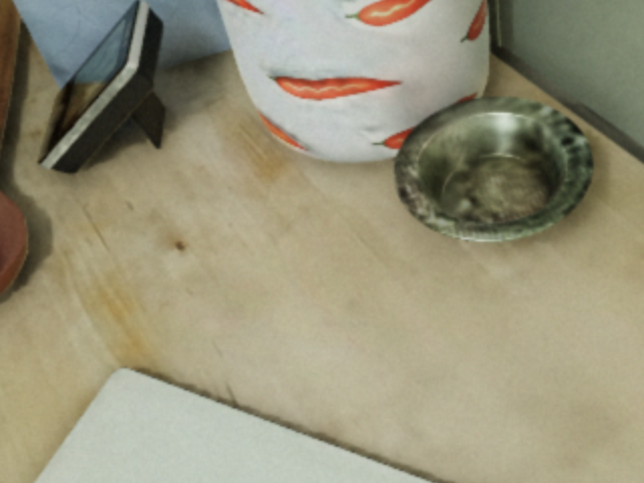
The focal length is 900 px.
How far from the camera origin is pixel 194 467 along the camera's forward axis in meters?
0.369

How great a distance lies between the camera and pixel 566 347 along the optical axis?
0.375 meters

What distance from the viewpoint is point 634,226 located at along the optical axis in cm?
40.5

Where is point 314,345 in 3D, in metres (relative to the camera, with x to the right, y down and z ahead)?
(-0.002, 0.044, 0.402)

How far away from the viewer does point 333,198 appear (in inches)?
17.89

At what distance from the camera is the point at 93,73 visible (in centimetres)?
48.3

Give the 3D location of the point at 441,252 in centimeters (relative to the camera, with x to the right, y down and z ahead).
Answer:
(5.6, 0.4, 41.9)

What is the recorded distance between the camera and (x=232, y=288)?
0.431m

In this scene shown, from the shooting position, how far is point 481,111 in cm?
43.8

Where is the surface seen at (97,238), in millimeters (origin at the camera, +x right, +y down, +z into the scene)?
(-112, -3, 470)

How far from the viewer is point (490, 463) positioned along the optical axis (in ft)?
1.153

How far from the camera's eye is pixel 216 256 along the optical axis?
0.446 m
